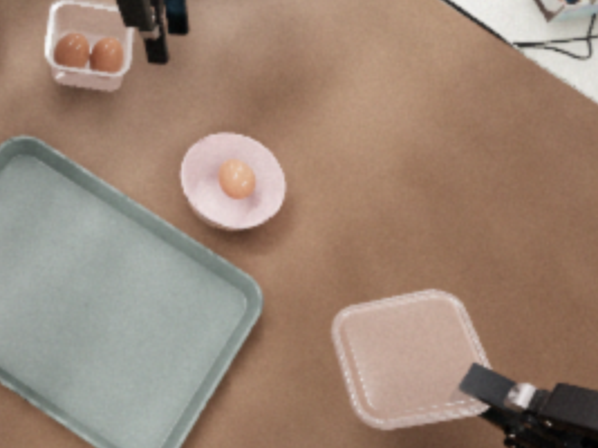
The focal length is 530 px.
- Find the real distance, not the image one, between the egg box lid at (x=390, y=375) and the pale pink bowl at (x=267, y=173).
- Approximately 0.312 m
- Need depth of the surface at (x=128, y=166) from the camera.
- Approximately 0.626 m
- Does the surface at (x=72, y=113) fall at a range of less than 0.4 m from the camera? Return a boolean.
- False
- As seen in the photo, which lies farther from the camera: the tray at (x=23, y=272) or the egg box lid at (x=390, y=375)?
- The tray
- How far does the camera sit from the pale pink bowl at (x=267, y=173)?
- Approximately 0.660 m
